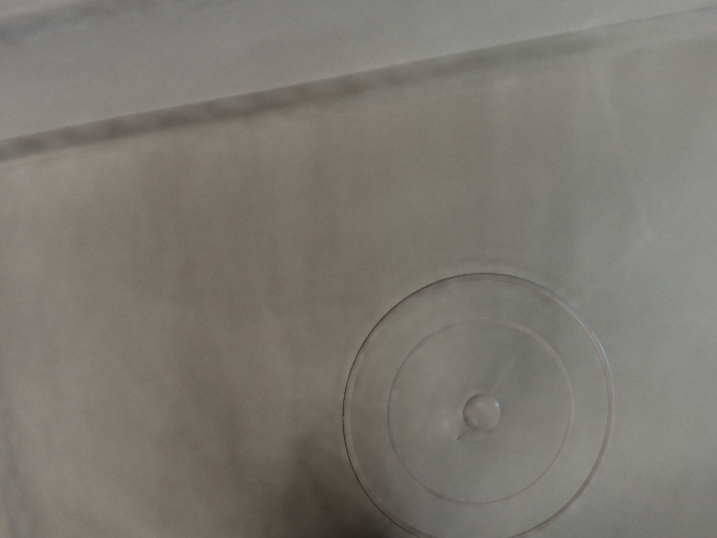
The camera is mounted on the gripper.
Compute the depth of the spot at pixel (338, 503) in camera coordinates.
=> Around 0.173 metres.
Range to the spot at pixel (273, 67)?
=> I'd estimate 0.143 metres.
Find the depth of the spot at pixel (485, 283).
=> Depth: 0.174 metres.
